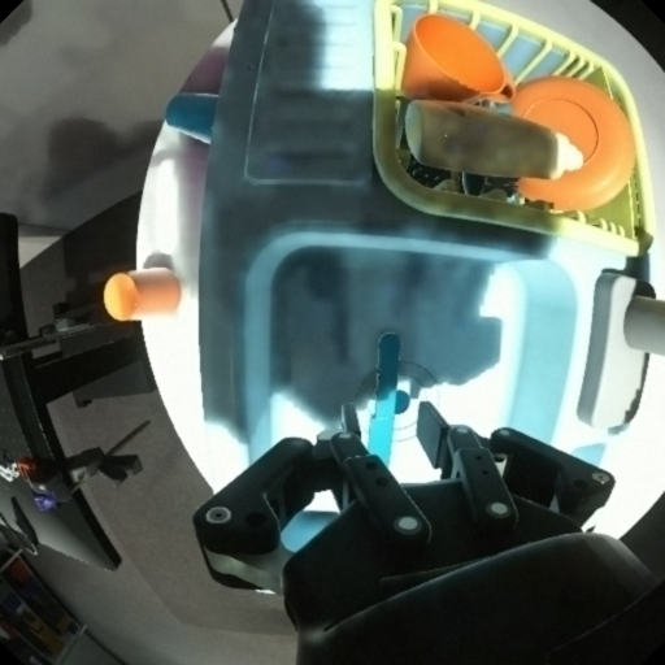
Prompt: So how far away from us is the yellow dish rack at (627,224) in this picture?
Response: 11 cm

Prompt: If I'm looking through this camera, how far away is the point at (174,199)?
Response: 21 cm

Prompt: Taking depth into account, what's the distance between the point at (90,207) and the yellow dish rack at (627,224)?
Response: 175 cm

